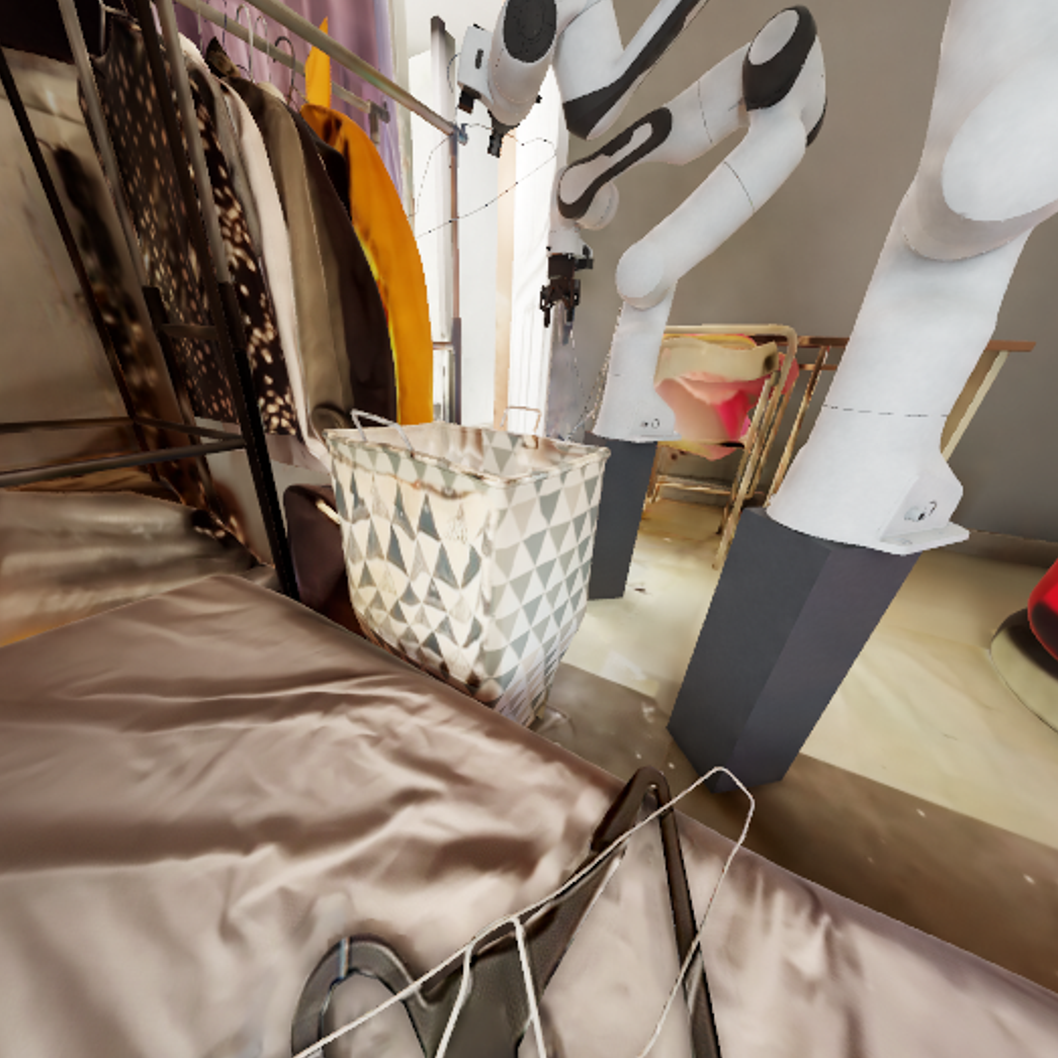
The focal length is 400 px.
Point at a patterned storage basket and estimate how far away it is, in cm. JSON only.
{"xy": [494, 543], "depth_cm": 43.6}
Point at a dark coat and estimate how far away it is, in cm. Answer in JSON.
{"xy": [373, 342], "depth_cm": 77.9}
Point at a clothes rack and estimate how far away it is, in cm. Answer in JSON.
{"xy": [312, 35], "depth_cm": 62.4}
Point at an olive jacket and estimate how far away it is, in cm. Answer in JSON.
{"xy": [284, 148], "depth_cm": 65.1}
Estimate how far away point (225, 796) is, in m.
0.334
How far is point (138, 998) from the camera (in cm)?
23.5
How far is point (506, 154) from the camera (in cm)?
185.0
